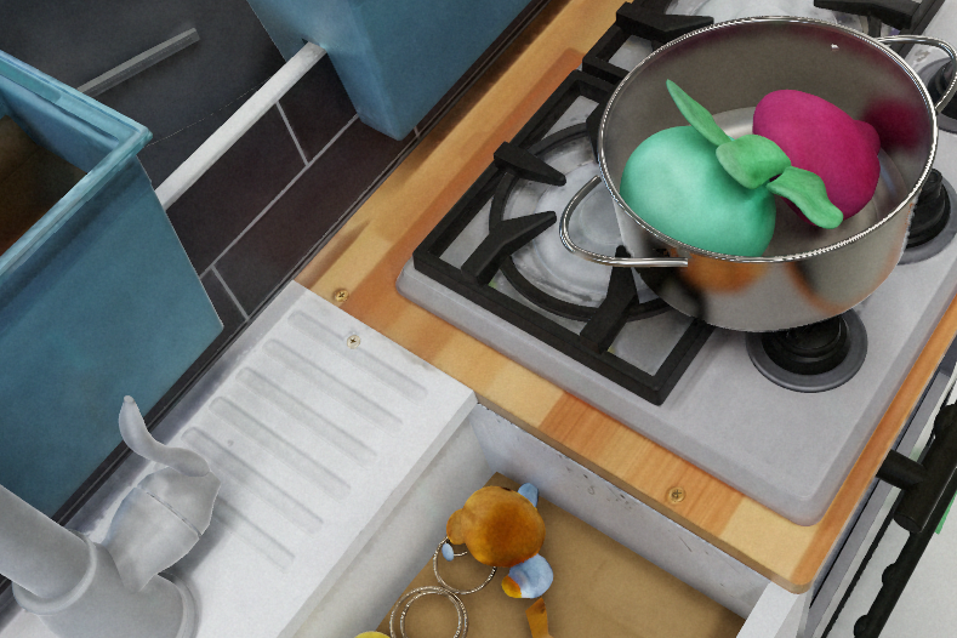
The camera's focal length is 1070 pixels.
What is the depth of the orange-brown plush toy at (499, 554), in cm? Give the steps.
True size ≈ 5.1 cm
Edges: (488, 486), (506, 593)
Apparent size = √((506 − 488)² + (593 − 486)²) = 109 px
Distance = focal length × true size ÷ apparent size = 1070 × 5.1 ÷ 109 = 50.1 cm
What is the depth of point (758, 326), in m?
0.421
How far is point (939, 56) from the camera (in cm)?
53.4
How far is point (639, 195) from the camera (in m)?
0.419
